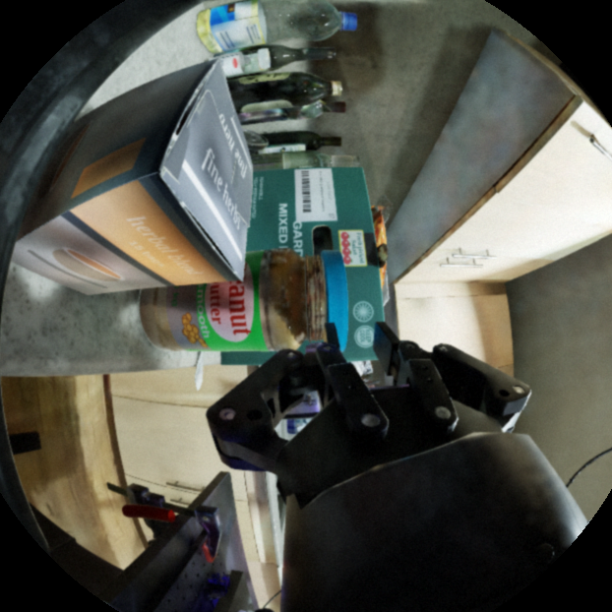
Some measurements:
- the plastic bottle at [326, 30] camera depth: 0.23 meters.
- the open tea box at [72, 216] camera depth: 0.05 meters.
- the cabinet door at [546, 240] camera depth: 0.55 meters.
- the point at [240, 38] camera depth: 0.23 meters.
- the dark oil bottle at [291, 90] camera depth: 0.34 meters.
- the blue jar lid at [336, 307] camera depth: 0.18 meters.
